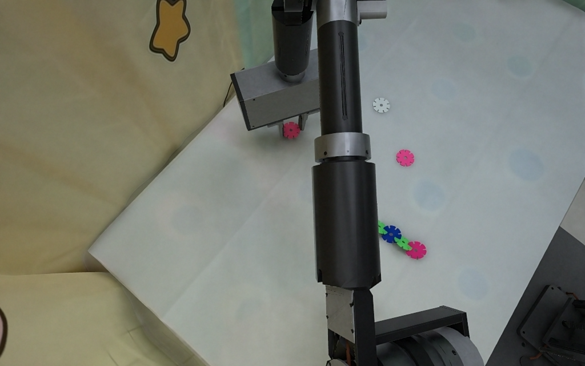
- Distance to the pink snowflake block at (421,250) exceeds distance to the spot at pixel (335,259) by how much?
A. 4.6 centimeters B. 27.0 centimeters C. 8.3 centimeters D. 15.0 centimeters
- B
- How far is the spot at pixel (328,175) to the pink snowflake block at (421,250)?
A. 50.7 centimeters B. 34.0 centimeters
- B
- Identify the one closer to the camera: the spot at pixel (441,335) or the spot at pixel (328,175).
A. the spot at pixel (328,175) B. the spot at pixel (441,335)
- A
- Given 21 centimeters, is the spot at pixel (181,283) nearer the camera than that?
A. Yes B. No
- B
